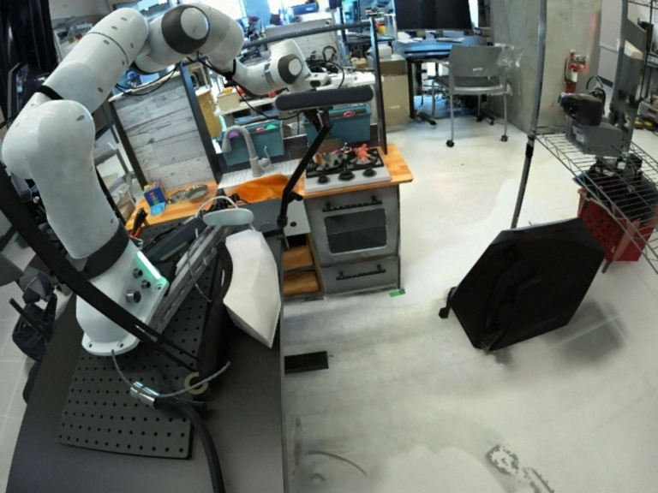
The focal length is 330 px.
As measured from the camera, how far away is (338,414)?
1.091 m

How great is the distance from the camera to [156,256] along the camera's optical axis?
2.128 ft

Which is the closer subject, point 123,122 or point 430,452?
point 430,452

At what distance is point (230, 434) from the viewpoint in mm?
424

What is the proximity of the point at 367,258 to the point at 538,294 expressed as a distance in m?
0.675

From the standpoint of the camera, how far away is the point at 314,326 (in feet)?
4.589

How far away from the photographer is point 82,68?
1.191 feet

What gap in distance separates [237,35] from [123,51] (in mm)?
304

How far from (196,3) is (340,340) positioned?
1.242 m

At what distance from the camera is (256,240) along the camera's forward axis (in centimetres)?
61.3

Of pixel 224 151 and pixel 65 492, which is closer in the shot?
pixel 65 492

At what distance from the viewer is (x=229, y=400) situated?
46.6 cm

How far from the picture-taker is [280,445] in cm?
40.6

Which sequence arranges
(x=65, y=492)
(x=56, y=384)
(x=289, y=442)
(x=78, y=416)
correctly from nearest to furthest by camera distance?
(x=65, y=492), (x=78, y=416), (x=56, y=384), (x=289, y=442)

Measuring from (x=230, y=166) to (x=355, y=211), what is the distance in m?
0.555

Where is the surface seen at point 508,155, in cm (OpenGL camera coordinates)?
(137.1, 69.7, -223.2)

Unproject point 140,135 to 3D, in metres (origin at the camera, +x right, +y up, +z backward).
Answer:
(-0.757, 0.445, -1.140)
